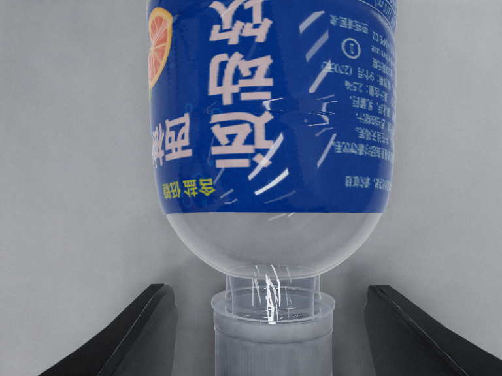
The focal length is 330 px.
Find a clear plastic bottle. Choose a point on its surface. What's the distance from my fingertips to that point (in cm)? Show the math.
Where the fingertips would meet: pixel (271, 327), depth ≈ 9.9 cm
Clear plastic bottle: pixel (254, 198), depth ≈ 6.2 cm
Ahead = object depth - fingertip depth = 6.2 - 9.9 = -3.7 cm
Right of the fingertips ≈ -0.6 cm
Down from the fingertips ≈ -4.0 cm
Straight-line distance = √(ahead² + right² + down²) = √((-3.7)² + (-0.6)² + (-4.0)²) = 5.5 cm
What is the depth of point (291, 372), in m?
0.072
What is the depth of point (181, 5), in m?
0.070
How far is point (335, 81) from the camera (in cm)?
6.2
